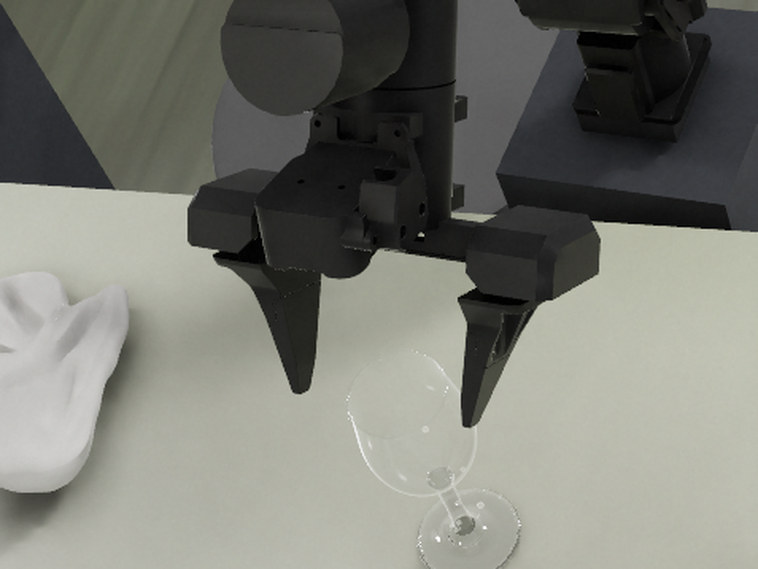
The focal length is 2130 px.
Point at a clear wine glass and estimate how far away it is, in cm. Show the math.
Location: (415, 447)
Endpoints: (389, 487), (476, 444)
Span in the image = √((476 - 389)² + (487 - 444)²) = 97 px
Actual span ≈ 4.7 cm
Distance from the camera = focal length × actual span / span in the image = 2130 × 4.7 / 97 = 103.2 cm
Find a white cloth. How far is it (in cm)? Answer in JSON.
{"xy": [53, 409], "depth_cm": 121.2}
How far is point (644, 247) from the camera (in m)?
1.180
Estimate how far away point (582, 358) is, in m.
1.153
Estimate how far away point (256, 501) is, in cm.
117.3
